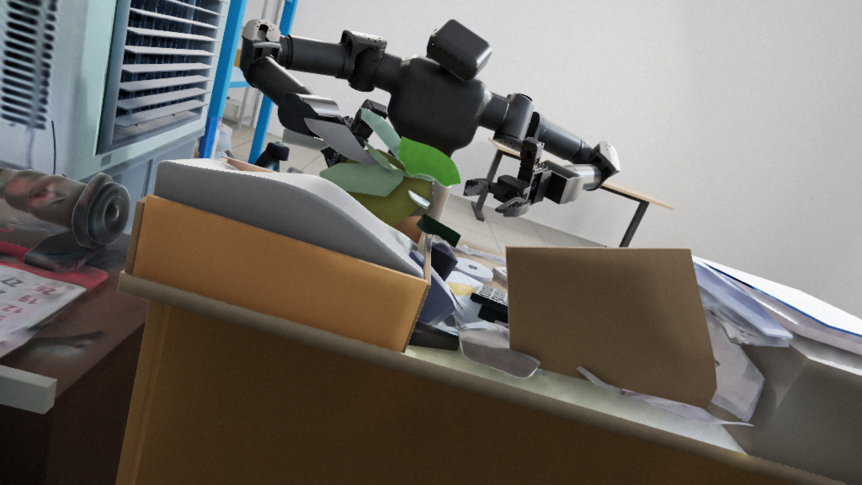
More than 10 cm wide: is that true of the cardboard sheet at (561,307)? -> Yes
Which one is deeper in the image, the grey-brown cylinder or the large grey bag at (254,192)? Reply in plain English. -> Of the large grey bag at (254,192) and the grey-brown cylinder, the camera is farther from the grey-brown cylinder.
How far away does the orange-brown open container at (389,308) sit from the point where this was shot? Reply in plain English. -> From the viewpoint of this photo, the orange-brown open container at (389,308) is 61.7 cm away.
